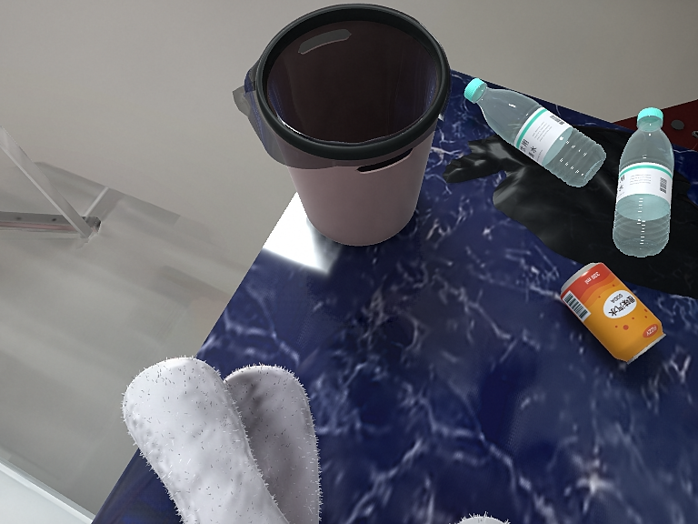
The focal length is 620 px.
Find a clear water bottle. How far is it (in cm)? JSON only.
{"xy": [649, 237], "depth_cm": 74.0}
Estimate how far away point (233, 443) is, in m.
0.574
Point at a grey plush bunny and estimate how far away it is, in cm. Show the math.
Position in the image: (201, 431)
Opposite edges: (132, 439), (316, 439)
Size in pixels = 316 - 132 = 184 px
True size ~ 18.4 cm
Distance = focal length * true size / size in pixels = 620 * 18.4 / 184 = 62.0 cm
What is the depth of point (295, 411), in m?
0.648
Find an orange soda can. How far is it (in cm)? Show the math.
Position in the image: (618, 323)
Opposite edges: (574, 274), (647, 350)
Size in pixels = sqrt((647 - 574)**2 + (350 - 274)**2) = 105 px
True size ~ 11.5 cm
Distance = focal length * true size / size in pixels = 620 * 11.5 / 105 = 67.9 cm
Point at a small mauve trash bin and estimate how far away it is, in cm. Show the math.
Position in the image: (328, 96)
Opposite edges: (301, 16), (417, 199)
Size in pixels = sqrt((417 - 301)**2 + (199 - 16)**2) = 217 px
True size ~ 25.2 cm
Distance = focal length * true size / size in pixels = 620 * 25.2 / 217 = 72.0 cm
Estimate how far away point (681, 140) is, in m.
1.414
